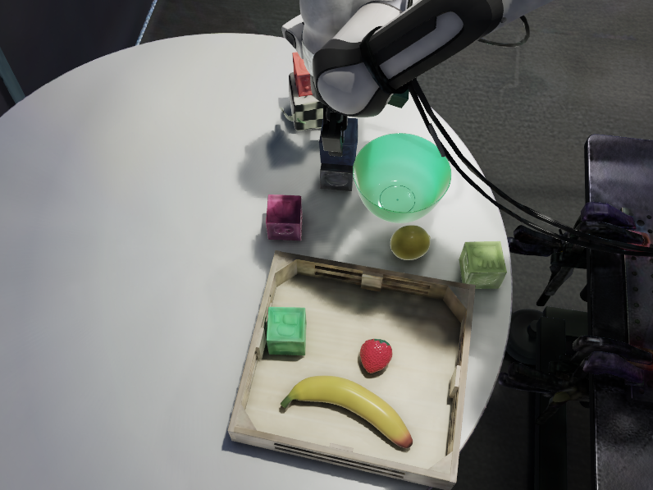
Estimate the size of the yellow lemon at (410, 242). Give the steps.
Real size ≈ 5.9 cm
Opposite edges: (390, 242), (429, 242)
Size in the image = 429 − 390 = 39 px
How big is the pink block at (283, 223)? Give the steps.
Real size ≈ 7.4 cm
Opposite edges: (283, 240), (285, 195)
Size in the image = √((285 − 283)² + (240 − 195)²) = 45 px
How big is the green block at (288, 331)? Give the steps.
Real size ≈ 5.6 cm
Opposite edges: (266, 331), (305, 331)
Size in the image = 305 − 266 = 39 px
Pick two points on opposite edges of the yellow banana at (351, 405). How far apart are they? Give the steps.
Real size ≈ 15.6 cm
Opposite edges: (294, 386), (404, 423)
Size in the image = √((404 − 294)² + (423 − 386)²) = 116 px
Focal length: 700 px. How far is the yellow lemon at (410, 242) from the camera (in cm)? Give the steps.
Distance from the camera = focal length × real size ÷ size in the image = 700 × 5.9 ÷ 39 = 105.9 cm
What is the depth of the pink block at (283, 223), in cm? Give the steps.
Distance from the camera = focal length × real size ÷ size in the image = 700 × 7.4 ÷ 45 = 115.1 cm
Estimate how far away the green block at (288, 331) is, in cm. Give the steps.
Distance from the camera = focal length × real size ÷ size in the image = 700 × 5.6 ÷ 39 = 100.5 cm
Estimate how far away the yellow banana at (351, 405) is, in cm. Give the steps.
Distance from the camera = focal length × real size ÷ size in the image = 700 × 15.6 ÷ 116 = 94.1 cm
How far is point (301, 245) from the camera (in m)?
1.132
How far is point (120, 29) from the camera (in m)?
2.270
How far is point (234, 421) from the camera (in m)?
0.938
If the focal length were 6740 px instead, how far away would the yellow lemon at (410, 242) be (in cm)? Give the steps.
Distance from the camera = focal length × real size ÷ size in the image = 6740 × 5.9 ÷ 39 = 1019.6 cm
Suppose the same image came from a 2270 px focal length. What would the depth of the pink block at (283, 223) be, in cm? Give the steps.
Distance from the camera = focal length × real size ÷ size in the image = 2270 × 7.4 ÷ 45 = 373.3 cm
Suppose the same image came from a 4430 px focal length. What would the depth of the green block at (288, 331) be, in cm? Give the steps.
Distance from the camera = focal length × real size ÷ size in the image = 4430 × 5.6 ÷ 39 = 636.1 cm
